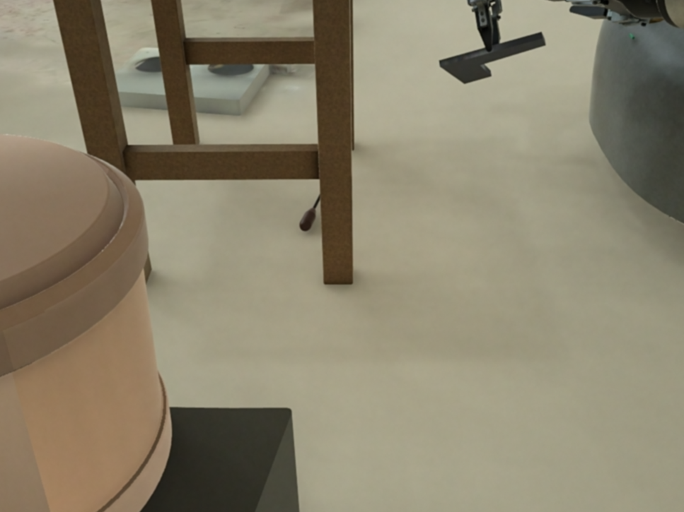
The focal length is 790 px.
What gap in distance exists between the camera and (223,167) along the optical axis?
0.871 m

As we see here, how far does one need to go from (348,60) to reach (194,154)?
20.1cm

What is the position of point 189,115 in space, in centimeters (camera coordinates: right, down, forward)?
(-23.5, -21.7, 121.7)

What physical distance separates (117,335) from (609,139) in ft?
2.731

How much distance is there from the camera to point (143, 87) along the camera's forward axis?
1.407 meters

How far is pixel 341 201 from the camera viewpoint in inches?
34.75

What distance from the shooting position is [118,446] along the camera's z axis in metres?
0.443

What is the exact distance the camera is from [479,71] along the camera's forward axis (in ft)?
3.910

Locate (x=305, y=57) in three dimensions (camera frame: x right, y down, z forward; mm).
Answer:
(-53, -295, 1171)

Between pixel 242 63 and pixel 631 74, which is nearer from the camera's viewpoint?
pixel 631 74

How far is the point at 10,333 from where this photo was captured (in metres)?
0.346

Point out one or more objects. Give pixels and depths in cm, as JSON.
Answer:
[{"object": "wooden stool", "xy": [331, 148], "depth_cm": 84.6}]

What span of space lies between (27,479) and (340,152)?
1.738ft

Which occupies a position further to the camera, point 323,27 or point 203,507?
point 323,27

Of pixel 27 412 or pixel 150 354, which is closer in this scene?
pixel 27 412

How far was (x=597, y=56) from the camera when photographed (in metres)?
1.124

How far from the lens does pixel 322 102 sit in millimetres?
817

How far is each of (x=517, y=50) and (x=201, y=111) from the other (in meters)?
0.558
